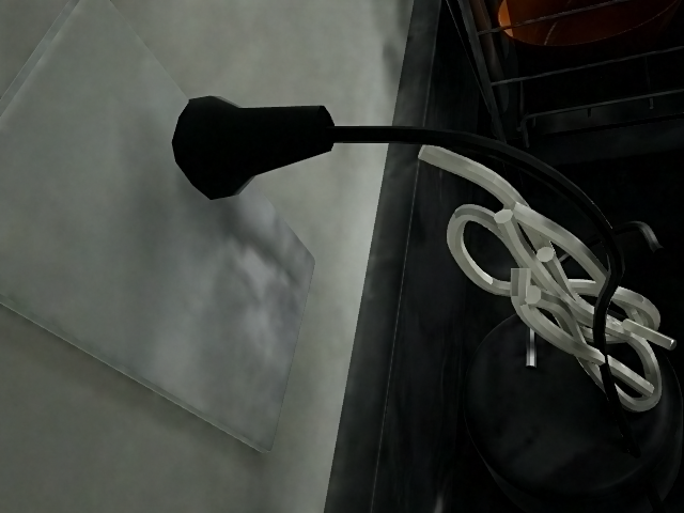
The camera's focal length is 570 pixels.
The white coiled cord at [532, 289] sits 15.2 centimeters from the camera.
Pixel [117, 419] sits 12.5 centimeters from the camera.
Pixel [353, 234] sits 25.0 centimeters from the camera.
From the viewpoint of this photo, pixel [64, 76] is 11.3 centimeters away.
